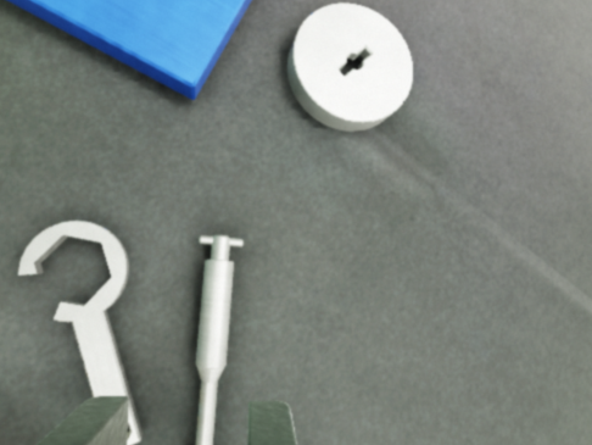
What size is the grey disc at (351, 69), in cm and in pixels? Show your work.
Physical size ≈ 5.5 cm
Opposite edges: (303, 21), (394, 112)
Apparent size = √((394 − 303)² + (112 − 21)²) = 129 px
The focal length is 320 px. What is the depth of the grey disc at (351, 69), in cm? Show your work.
Depth = focal length × physical size ÷ apparent size = 320 × 5.5 ÷ 129 = 13.6 cm
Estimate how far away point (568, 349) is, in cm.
14.9
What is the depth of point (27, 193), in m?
0.12
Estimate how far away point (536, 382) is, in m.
0.14
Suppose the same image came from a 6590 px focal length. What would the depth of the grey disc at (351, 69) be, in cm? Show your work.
Depth = focal length × physical size ÷ apparent size = 6590 × 5.5 ÷ 129 = 281.0 cm
